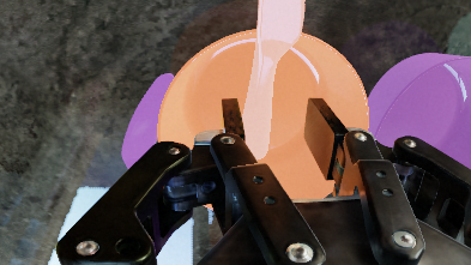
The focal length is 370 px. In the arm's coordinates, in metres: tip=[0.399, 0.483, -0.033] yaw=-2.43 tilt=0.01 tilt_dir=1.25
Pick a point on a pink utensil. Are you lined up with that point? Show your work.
Pink utensil: at (275, 43)
Going straight down, the gripper lands at: (261, 91)
Gap right in the image ≈ 0.003 m
Gap up in the image ≈ 0.030 m
Image right, in the arm's axes = (cos(yaw), sin(yaw)) = (cos(-2.43), sin(-2.43)) = (-0.757, -0.653)
Image up, in the arm's axes = (-sin(yaw), cos(yaw)) = (0.653, -0.757)
Move = gap right × image right + gap up × image up = 0.003 × (-0.757, -0.653) + 0.030 × (0.653, -0.757) = (0.017, -0.025) m
Goal = tip + move = (0.399, 0.483) + (0.017, -0.025) = (0.416, 0.458) m
Distance to move = √(0.017² + (-0.025)²) = 0.030 m
Lined up (within 0.02 m)? 0.030 ≥ 0.02, so no
